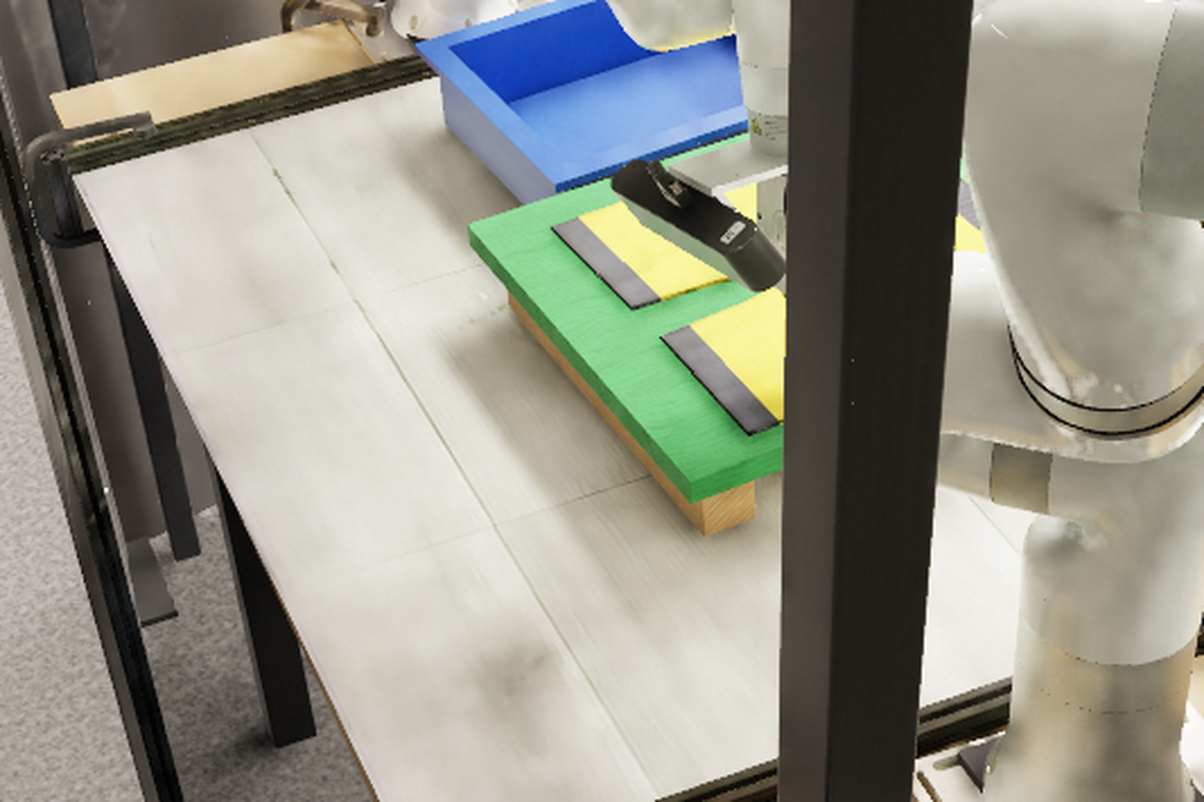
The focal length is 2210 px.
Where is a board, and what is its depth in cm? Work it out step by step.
Location: (597, 335)
Opposite edges: (582, 394), (712, 284)
Size in pixels = √((712 − 582)² + (394 − 284)²) = 170 px
Actual size ≈ 12.6 cm
Depth = focal length × actual size ÷ size in pixels = 2210 × 12.6 ÷ 170 = 163.8 cm
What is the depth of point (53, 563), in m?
2.792
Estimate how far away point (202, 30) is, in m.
2.470
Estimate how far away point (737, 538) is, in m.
1.515
